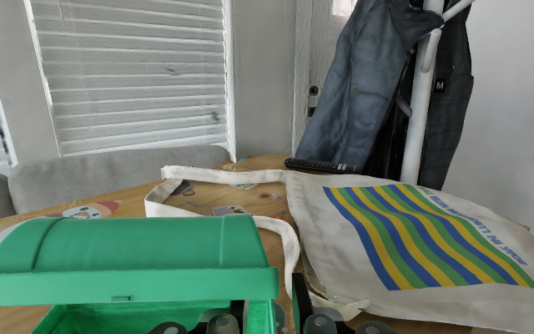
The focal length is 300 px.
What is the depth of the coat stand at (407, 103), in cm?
65.6
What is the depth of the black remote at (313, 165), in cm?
60.0
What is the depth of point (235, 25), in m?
1.57
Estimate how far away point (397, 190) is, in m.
0.50
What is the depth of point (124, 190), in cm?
51.6
